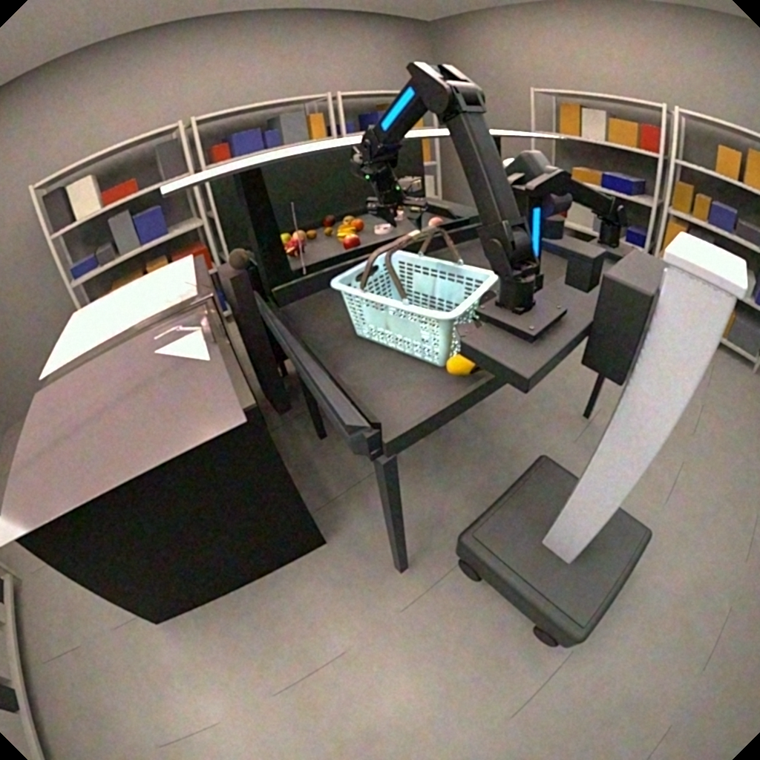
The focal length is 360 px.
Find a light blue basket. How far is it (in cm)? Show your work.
Position in the image: (372, 321)
Edge pixels: (374, 341), (455, 247)
Apparent span = √((455 − 374)² + (341 − 247)²) = 124 px
Actual span ≈ 37.8 cm
Distance from the camera = focal length × actual span ÷ apparent span = 360 × 37.8 ÷ 124 = 109.7 cm
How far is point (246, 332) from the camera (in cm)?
166.1
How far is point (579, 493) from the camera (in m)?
0.812
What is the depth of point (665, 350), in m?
0.481
